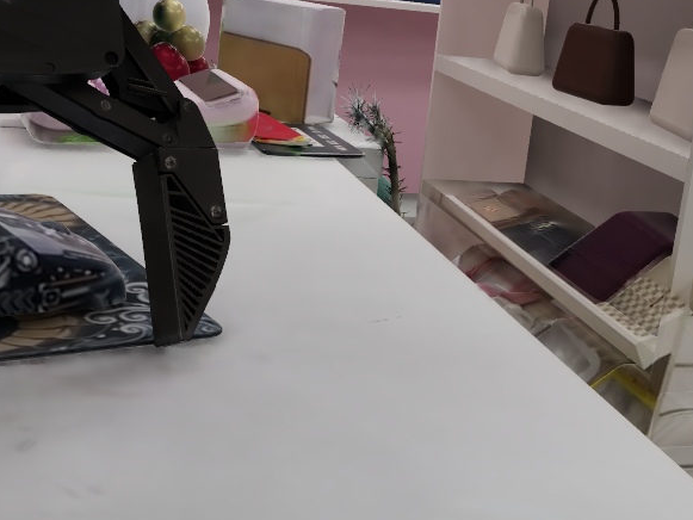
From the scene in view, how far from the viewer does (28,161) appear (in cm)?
72.7

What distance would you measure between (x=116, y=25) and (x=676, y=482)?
9.98 inches

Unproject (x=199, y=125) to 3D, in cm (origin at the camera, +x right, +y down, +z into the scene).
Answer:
(-5.6, -5.2, 44.1)

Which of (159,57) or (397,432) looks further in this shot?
(159,57)

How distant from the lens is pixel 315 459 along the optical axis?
1.198ft

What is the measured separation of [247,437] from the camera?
1.237ft

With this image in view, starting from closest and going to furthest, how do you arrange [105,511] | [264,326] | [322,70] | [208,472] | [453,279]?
[105,511], [208,472], [264,326], [453,279], [322,70]

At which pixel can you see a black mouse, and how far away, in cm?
(36, 277), 44.8 cm

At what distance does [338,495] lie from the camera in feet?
1.127

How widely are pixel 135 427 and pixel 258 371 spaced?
0.217 ft

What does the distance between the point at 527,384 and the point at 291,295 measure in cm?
12.9

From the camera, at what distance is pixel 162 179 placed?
16.91 inches

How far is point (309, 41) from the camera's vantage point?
3.057 ft

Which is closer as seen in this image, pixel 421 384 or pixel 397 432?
pixel 397 432

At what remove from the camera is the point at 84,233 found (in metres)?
0.576

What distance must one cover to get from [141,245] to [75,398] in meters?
0.190

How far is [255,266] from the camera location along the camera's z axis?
55.9 cm

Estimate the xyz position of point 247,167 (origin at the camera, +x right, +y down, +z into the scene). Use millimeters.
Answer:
(-66, -63, 774)
